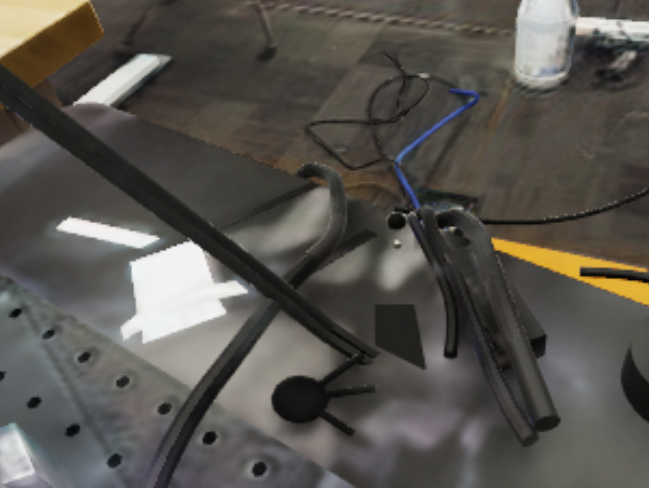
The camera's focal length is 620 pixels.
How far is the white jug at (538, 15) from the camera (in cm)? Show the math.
True span: about 16.4 cm
Endpoints: (517, 12), (577, 21)
Span in pixels = sqrt((577 - 517)^2 + (21 - 12)^2) = 61 px
Depth = focal length * true span / span in pixels = 620 * 16.4 / 61 = 166.7 cm
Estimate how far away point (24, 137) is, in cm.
41.6
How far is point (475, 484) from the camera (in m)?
0.23
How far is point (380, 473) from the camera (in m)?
0.24
